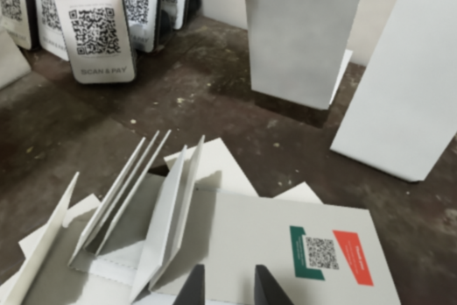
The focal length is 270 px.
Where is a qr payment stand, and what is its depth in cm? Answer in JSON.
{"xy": [88, 45], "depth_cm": 42.4}
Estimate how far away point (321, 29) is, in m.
0.246
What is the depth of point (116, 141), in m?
0.377
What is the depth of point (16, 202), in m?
0.323
